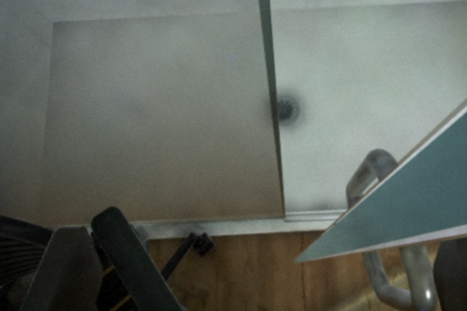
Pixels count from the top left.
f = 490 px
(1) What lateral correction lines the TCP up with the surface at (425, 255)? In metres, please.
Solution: Right: 0.102m.
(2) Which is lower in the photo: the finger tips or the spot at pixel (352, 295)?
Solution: The spot at pixel (352, 295).
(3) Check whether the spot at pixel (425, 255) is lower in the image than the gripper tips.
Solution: Yes.
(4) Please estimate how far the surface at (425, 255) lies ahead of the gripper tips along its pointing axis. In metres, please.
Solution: 0.117m.
